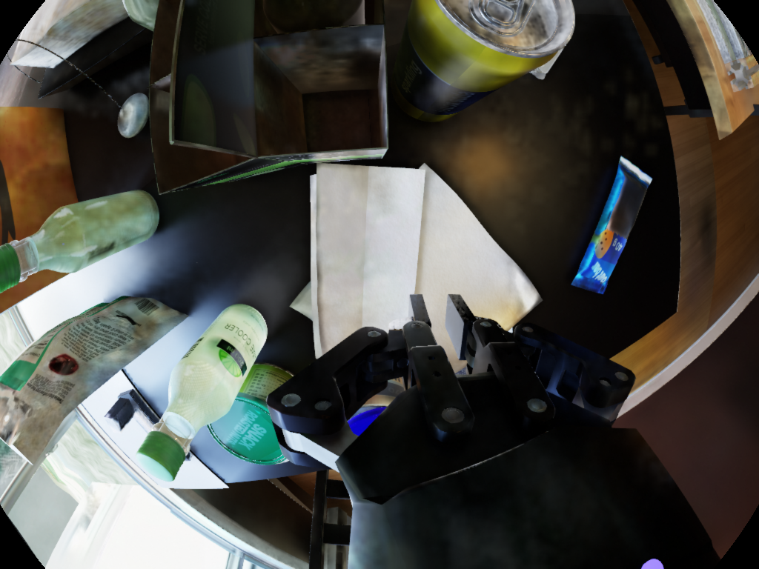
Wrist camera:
The separation between the fingertips and the blue snack packet @ 630,195 measures 23.2 centimetres.
The separation between the fingertips and pixel 123,424 measures 41.1 centimetres.
The separation between the fingertips and pixel 581,268 measures 17.7 centimetres.
The separation between the fingertips and pixel 263,332 measures 15.2 centimetres.
